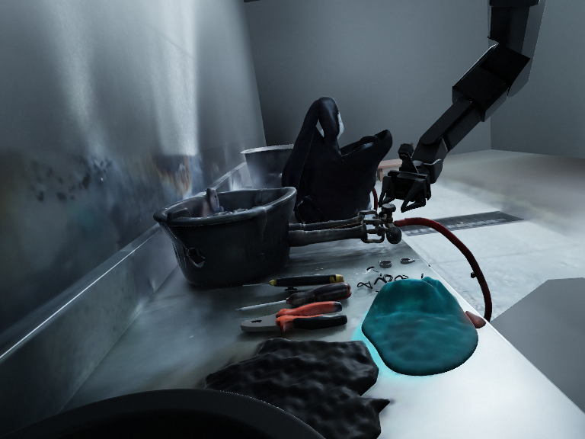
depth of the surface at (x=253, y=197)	105.0cm
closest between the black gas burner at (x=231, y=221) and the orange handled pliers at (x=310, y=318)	the orange handled pliers
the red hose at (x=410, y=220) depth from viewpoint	90.9cm
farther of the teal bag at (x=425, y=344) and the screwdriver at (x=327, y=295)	the screwdriver
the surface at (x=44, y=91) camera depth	61.9cm
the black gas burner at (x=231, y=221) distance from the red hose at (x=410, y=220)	42.2cm
